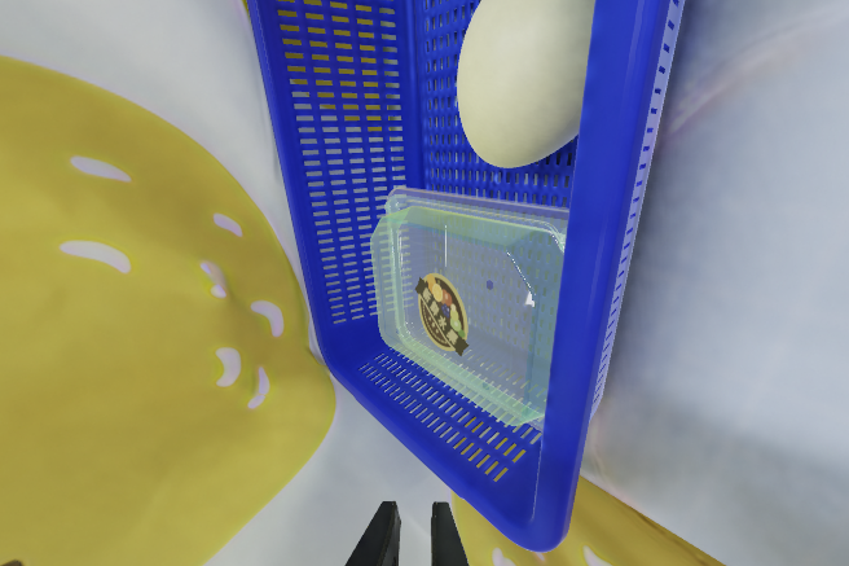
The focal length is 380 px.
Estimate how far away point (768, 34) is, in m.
0.146
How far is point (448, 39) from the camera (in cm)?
26.2
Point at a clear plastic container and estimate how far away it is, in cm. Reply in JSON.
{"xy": [513, 321], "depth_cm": 19.0}
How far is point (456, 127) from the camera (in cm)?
26.9
